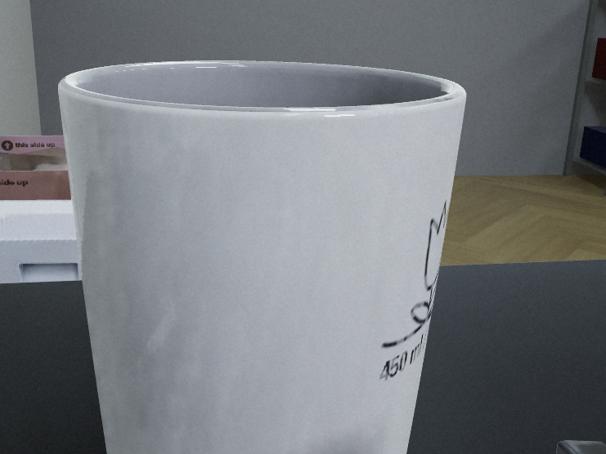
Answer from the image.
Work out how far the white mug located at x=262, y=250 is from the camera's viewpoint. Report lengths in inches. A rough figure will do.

approx. 4 inches

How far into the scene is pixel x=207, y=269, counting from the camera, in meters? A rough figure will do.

approx. 0.12 meters

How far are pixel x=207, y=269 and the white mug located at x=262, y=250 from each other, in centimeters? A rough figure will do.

approx. 1 centimeter

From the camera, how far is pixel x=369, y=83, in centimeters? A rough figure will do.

approx. 17 centimeters

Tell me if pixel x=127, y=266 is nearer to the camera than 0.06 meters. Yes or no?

no

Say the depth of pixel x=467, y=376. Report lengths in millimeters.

approx. 279 millimeters

